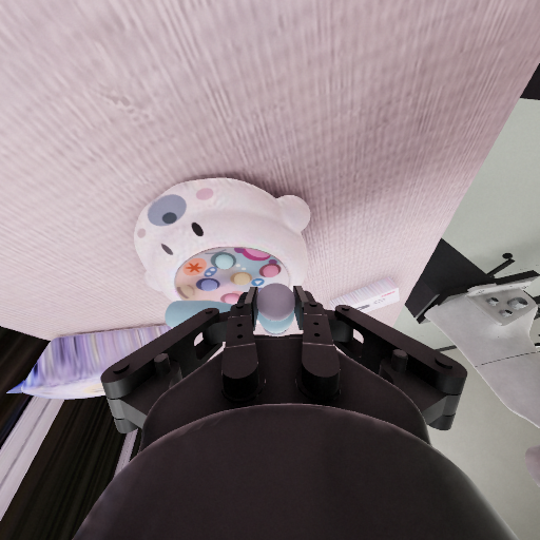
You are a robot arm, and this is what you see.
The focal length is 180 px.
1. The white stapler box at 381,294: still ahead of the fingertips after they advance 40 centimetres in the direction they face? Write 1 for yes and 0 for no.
0
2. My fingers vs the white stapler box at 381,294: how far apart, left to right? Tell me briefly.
From here, 20.4 centimetres right.
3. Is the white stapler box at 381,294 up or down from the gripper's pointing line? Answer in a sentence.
Go down.
